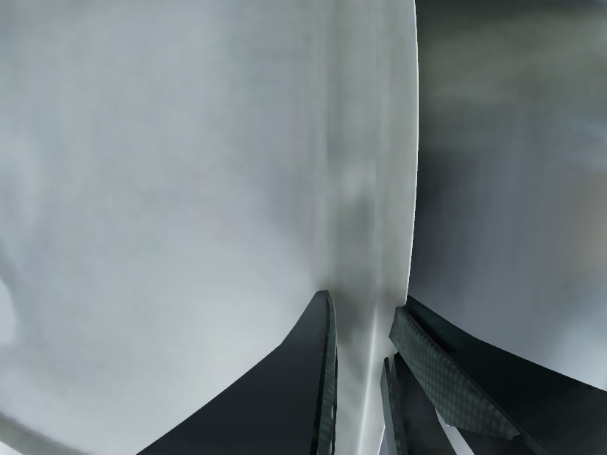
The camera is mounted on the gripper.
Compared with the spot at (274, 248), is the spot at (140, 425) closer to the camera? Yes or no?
no
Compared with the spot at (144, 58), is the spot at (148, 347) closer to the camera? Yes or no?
no
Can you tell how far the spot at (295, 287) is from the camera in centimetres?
Its depth is about 8.5 cm.
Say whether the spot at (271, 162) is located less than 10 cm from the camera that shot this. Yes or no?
yes
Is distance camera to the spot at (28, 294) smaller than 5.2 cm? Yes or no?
no
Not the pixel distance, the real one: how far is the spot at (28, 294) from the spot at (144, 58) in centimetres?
The distance is about 10.1 cm.
